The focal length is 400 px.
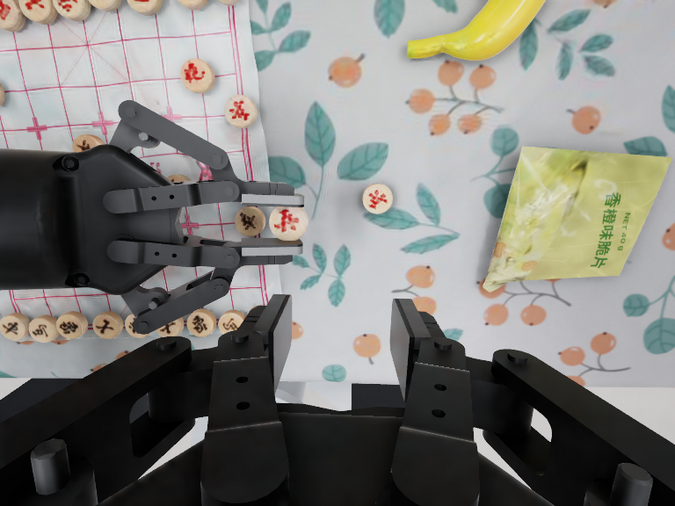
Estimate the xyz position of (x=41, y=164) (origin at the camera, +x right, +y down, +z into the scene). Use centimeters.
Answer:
(-14.4, -4.3, 19.4)

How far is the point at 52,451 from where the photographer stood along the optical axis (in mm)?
68

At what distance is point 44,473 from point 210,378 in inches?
1.64

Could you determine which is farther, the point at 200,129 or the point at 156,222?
the point at 200,129

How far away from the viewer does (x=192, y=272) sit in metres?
0.356

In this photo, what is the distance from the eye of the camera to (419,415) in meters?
0.072

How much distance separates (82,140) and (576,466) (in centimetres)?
37.6

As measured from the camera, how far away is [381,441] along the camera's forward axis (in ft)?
0.243

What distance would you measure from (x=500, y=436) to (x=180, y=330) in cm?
31.7

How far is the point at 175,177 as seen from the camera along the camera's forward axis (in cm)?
32.6

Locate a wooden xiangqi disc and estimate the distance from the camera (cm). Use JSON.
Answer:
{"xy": [39, 328], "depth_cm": 36.4}

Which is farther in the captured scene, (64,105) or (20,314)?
(20,314)

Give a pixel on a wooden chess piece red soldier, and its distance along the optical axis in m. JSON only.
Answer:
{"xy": [294, 227], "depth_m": 0.254}

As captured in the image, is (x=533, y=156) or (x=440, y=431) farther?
(x=533, y=156)

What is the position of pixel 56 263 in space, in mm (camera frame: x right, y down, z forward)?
(-139, 5, 198)

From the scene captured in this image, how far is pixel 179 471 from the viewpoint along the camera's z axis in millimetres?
66

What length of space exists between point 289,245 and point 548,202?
0.663 feet

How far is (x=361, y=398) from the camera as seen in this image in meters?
0.570

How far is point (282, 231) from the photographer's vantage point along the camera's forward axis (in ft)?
0.836

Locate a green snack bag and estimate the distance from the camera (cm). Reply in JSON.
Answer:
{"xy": [556, 224], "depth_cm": 31.2}

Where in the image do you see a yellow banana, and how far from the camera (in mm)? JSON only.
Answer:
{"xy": [502, 27], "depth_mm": 274}

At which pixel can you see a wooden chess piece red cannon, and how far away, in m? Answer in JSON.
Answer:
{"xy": [191, 69], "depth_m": 0.306}
